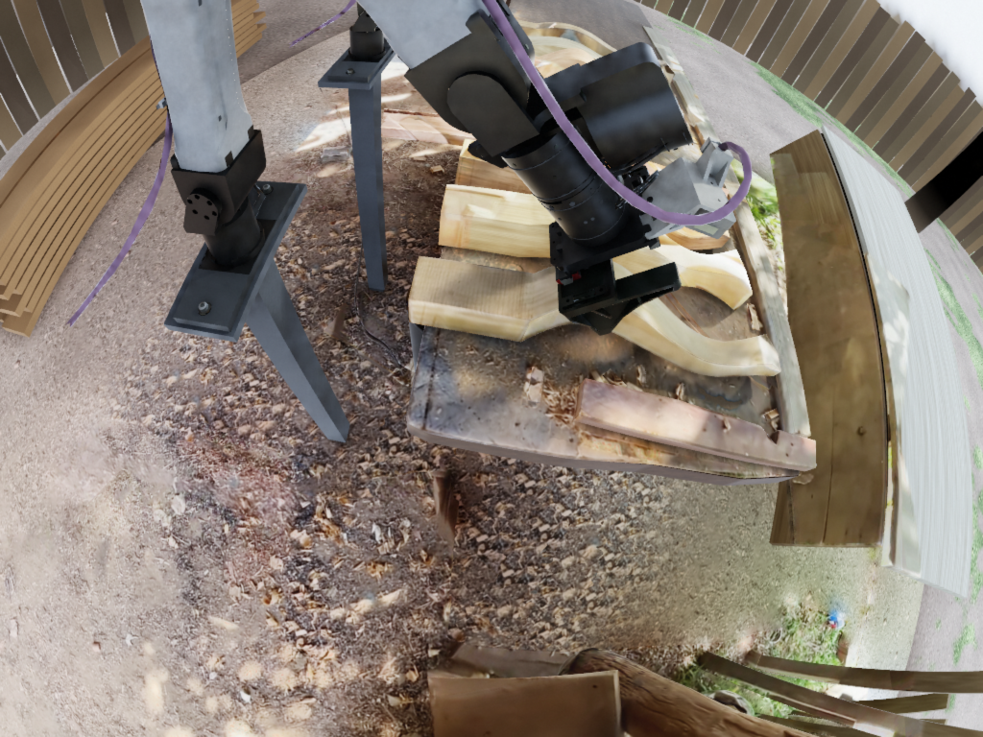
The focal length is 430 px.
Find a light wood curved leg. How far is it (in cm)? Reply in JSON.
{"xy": [464, 304], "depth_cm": 39.1}
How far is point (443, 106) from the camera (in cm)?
21.9
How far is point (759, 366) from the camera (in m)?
0.437
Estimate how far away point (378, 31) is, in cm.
56.7
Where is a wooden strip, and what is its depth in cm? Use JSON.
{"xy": [627, 403], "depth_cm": 40.7}
